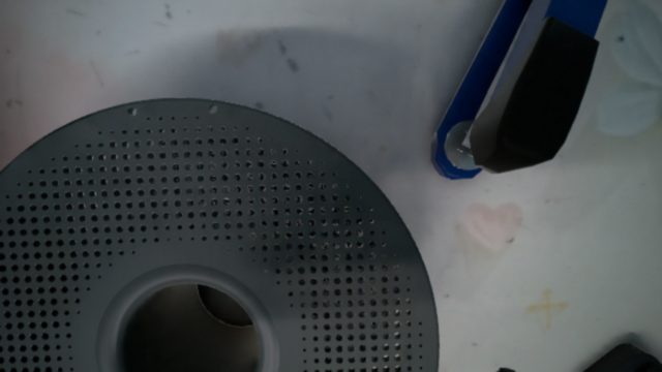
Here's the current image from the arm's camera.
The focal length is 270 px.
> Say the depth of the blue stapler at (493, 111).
It's roughly 11.9 centimeters from the lens.
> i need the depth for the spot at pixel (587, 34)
Approximately 11.7 centimeters.
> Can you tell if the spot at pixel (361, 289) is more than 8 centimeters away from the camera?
yes
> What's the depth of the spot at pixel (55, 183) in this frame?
10.5 centimeters or so.
